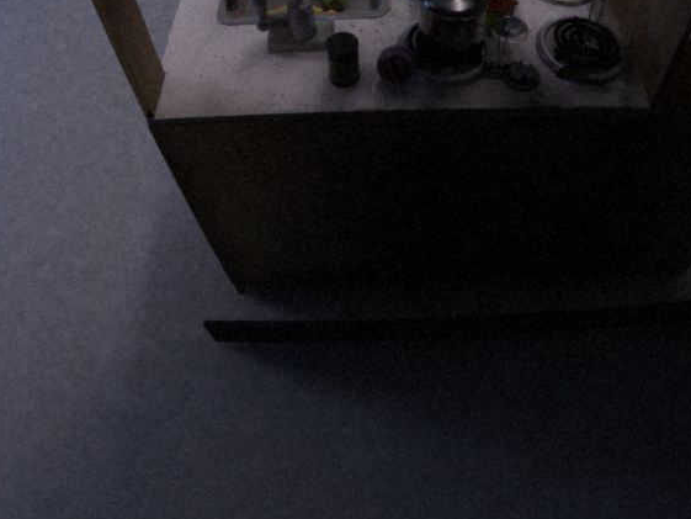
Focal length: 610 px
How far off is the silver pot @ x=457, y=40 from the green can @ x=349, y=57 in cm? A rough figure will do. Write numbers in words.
Fourteen centimetres.
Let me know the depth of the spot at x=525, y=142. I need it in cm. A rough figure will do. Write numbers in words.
Eighty-one centimetres.
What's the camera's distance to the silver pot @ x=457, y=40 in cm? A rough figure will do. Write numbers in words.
Seventy-four centimetres.
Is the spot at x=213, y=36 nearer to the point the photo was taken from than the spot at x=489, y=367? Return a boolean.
True
